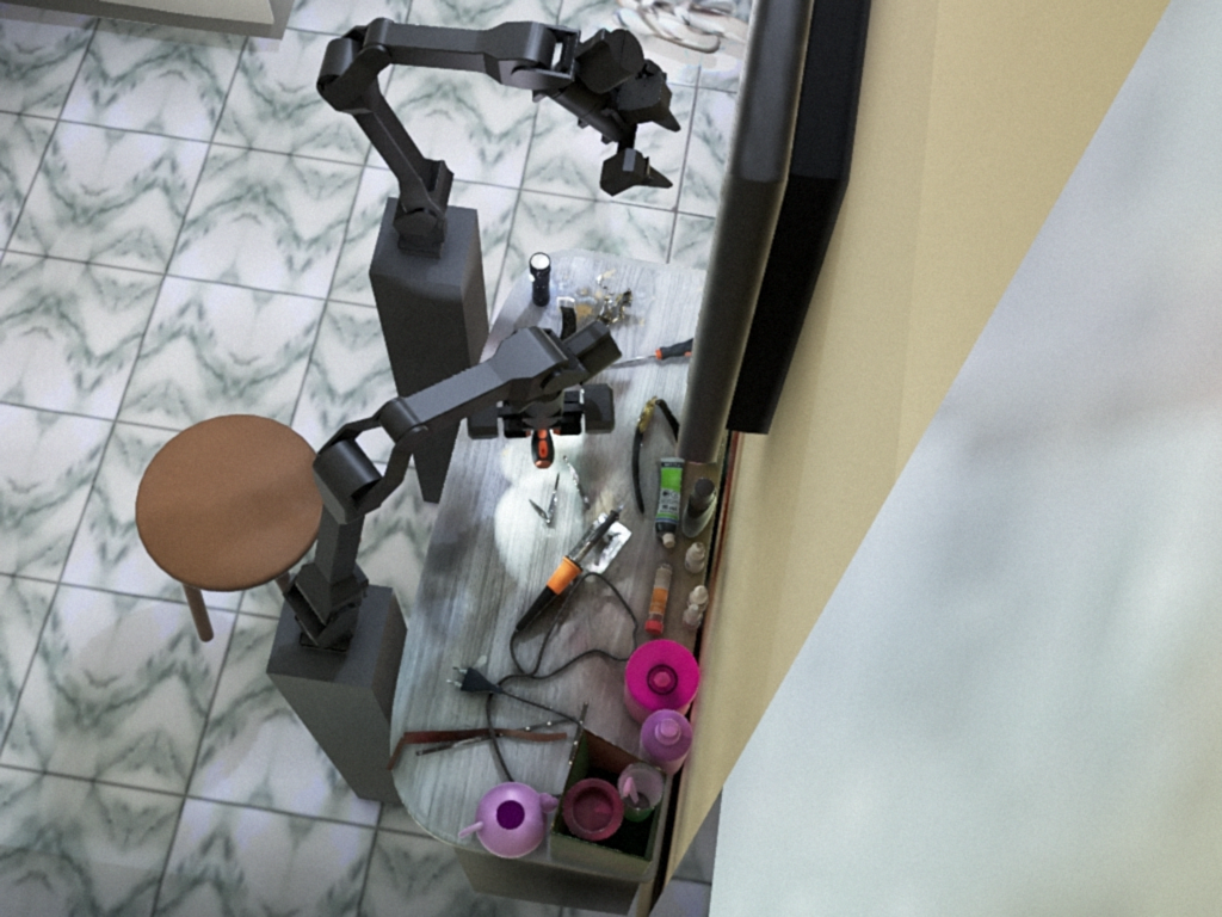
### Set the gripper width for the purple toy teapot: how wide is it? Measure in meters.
0.09 m

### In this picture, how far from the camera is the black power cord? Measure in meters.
1.76 m

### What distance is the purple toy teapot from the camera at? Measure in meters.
1.64 m

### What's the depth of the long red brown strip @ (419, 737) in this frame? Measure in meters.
1.74 m

